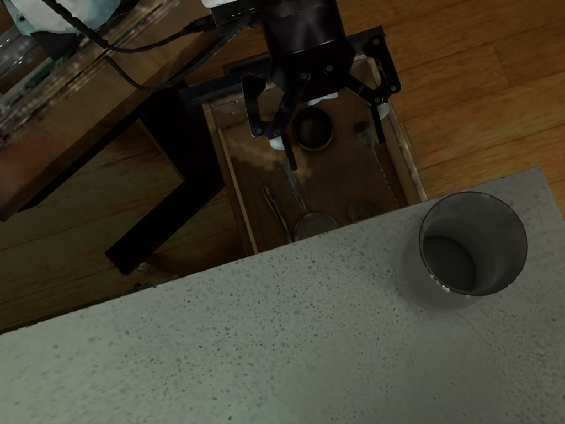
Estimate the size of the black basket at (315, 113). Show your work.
Actual size ≈ 7.0 cm
Edges: (312, 107), (312, 151)
Size in pixels = 151 - 107 = 44 px
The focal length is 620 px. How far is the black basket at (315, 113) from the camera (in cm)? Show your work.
Distance from the camera = focal length * actual size / size in pixels = 620 * 7.0 / 44 = 98.6 cm
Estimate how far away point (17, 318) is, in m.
1.57
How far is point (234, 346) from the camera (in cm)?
61.8
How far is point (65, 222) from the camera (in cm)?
162.5
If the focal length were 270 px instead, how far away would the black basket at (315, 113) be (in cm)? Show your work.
Distance from the camera = focal length * actual size / size in pixels = 270 * 7.0 / 44 = 43.0 cm
